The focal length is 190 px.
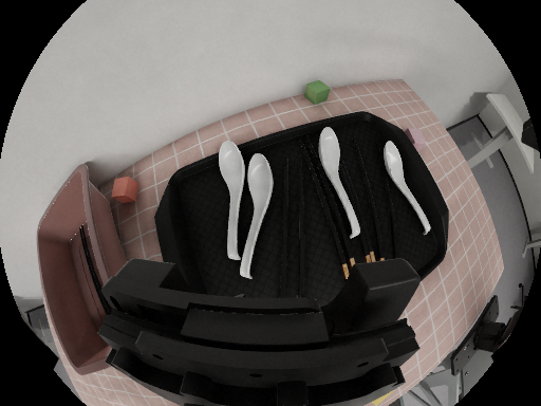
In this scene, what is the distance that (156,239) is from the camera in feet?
0.804

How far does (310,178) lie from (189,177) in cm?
18.1

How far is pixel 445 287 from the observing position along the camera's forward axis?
20.2 cm

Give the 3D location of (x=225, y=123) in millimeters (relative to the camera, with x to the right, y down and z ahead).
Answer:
(-79, -141, 307)

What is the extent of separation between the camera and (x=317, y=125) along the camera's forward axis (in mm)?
285

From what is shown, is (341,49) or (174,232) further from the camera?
(341,49)

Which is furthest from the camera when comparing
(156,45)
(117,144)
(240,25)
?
(117,144)

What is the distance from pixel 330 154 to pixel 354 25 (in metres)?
0.245

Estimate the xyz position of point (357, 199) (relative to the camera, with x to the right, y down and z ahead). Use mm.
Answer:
(123, -5, 247)

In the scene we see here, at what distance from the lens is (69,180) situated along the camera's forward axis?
7.38 inches

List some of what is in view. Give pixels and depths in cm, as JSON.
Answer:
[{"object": "white spoon", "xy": [230, 173], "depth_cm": 26.6}, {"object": "pink box", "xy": [64, 218], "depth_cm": 20.9}]

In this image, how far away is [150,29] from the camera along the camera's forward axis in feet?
0.379

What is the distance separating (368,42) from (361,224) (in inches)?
13.57

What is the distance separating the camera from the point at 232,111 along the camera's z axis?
306 mm

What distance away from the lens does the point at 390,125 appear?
27.1 centimetres

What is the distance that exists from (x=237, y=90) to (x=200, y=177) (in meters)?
0.153

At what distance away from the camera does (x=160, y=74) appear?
7.02 inches

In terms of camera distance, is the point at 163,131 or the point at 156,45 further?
the point at 163,131
